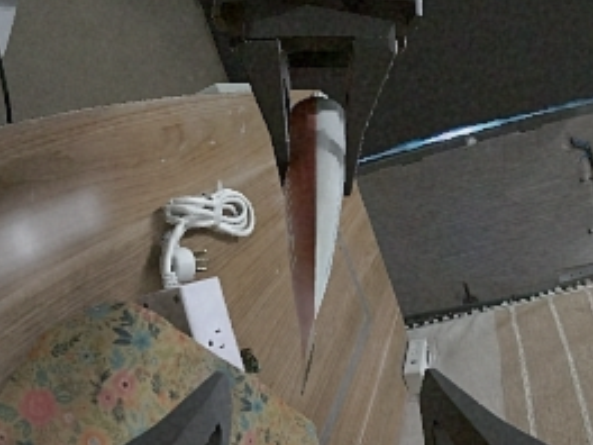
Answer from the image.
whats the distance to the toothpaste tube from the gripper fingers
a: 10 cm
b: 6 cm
b
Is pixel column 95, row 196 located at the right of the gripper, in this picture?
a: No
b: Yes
a
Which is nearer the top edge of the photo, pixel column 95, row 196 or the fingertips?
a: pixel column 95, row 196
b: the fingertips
a
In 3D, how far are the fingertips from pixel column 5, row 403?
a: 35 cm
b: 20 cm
b
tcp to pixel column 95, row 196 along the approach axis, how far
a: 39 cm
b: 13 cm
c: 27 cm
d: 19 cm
d
